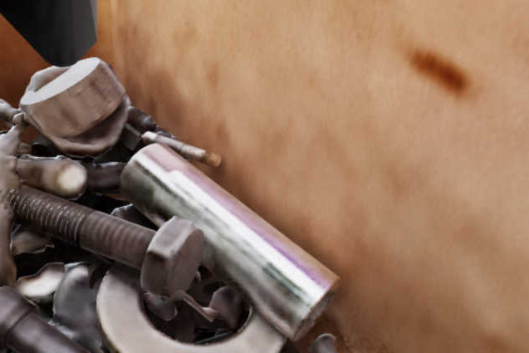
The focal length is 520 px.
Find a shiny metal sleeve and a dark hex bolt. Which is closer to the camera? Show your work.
Shiny metal sleeve: pixel (154, 168), depth ~ 13.6 cm
Dark hex bolt: pixel (148, 251), depth ~ 11.2 cm
Comparison: 11.2 < 13.6
Closer to the camera: dark hex bolt
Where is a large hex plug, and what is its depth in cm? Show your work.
Pixel: (85, 94)
Edge pixels: (35, 123), (117, 75)
Apparent size = sqrt((117 - 35)**2 + (123 - 75)**2) = 95 px
Physical size ~ 2.5 cm
Distance = focal length * physical size / apparent size = 520 * 2.5 / 95 = 13.7 cm
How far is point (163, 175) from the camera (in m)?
0.135
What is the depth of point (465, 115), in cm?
8.4
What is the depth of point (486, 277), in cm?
9.4
